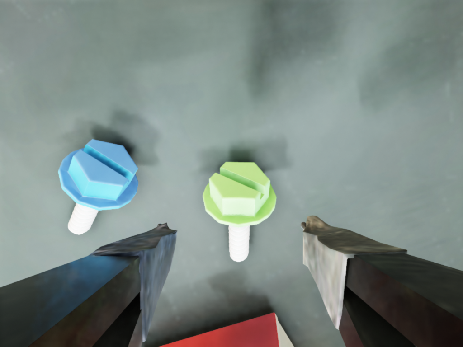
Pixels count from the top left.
Q: Lateral offset direction of the blue screw at (x=99, y=165) relative to the TCP: left or right?
A: left
Q: aim check on the surface at (x=11, y=74), tolerance 2 inches
Yes or no?
A: no
Q: How far apart are the fingertips and the green screw at (x=238, y=185)?
A: 1.4 inches
Q: Is the surface at (x=217, y=293) sitting left or right of the fingertips?
A: left
Q: The gripper must shift which way to line up with the surface at (x=418, y=72), left or right?
A: right
Q: How far does the hand need to go straight ahead to be even with the blue screw at (x=99, y=165)?
A: 1.4 inches
Q: By how much should the gripper move forward to bring its tips level with the surface at (x=11, y=74)?
A: 2.3 inches
